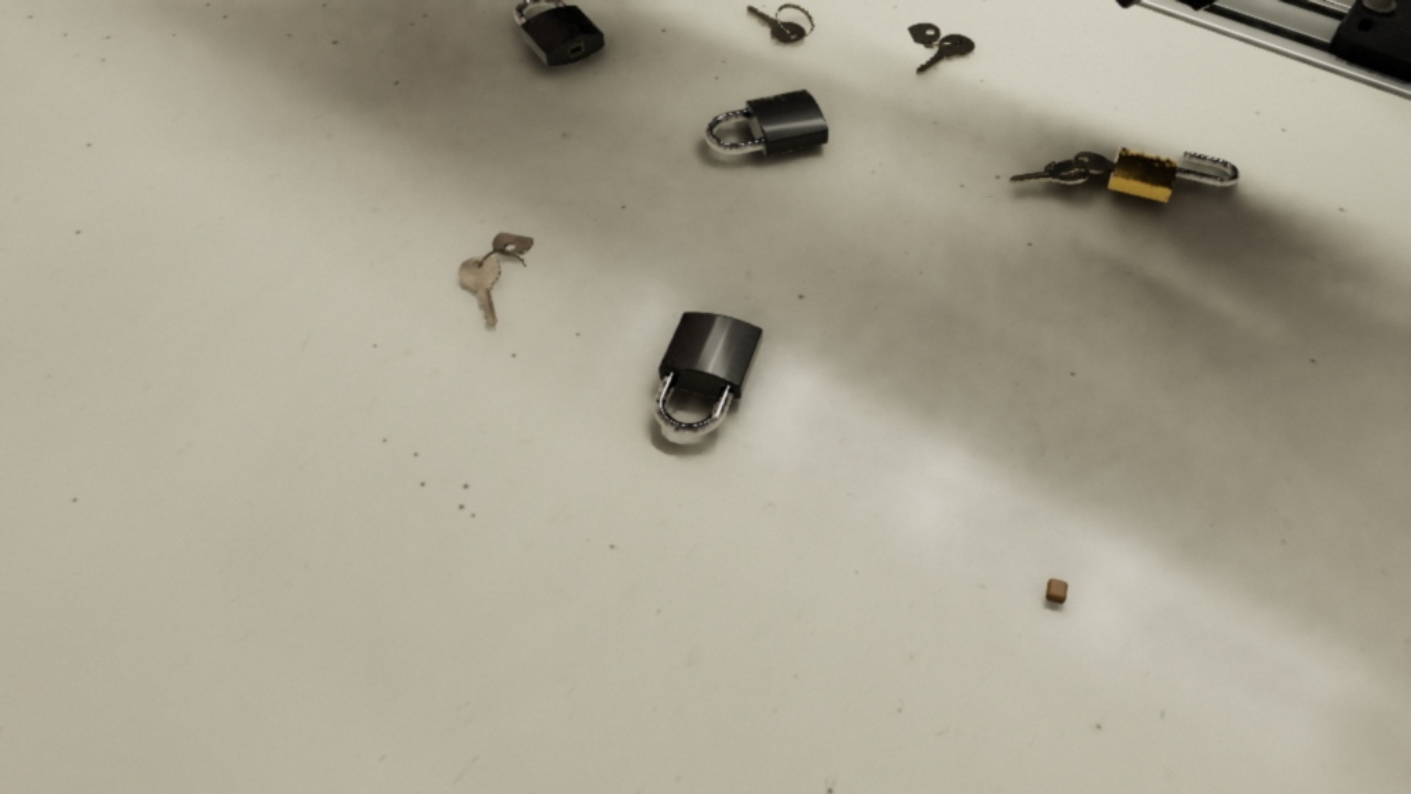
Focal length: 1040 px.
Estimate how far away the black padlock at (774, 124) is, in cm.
46.3
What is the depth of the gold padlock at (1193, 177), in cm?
45.8
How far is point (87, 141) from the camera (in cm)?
48.1
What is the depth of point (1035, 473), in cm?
35.9
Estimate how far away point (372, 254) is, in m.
0.431
